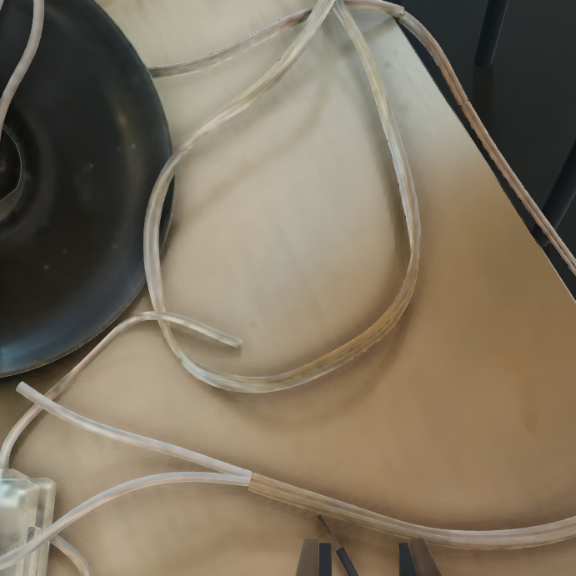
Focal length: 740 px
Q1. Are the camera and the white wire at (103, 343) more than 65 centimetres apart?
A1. nope

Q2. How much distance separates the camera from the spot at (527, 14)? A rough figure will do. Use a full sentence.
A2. The camera depth at the spot at (527, 14) is 129 centimetres.

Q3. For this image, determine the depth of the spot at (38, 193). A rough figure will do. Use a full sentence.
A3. From the look of it, the spot at (38, 193) is 26 centimetres from the camera.

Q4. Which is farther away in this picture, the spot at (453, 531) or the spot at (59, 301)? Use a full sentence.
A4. Between the spot at (59, 301) and the spot at (453, 531), the one that lies farther from the camera is the spot at (59, 301).

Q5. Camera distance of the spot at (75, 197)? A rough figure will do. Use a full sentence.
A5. Along the camera's viewing axis, the spot at (75, 197) is 27 centimetres out.

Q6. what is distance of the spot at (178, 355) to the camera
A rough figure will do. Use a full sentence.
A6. Looking through the camera, the spot at (178, 355) is about 26 centimetres away.

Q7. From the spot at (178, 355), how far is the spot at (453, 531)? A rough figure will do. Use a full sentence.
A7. The 3D distance between the spot at (178, 355) and the spot at (453, 531) comes to 11 centimetres.

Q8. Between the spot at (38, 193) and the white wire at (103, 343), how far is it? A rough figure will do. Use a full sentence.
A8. Measured point to point, the white wire at (103, 343) and the spot at (38, 193) are 6 centimetres apart.

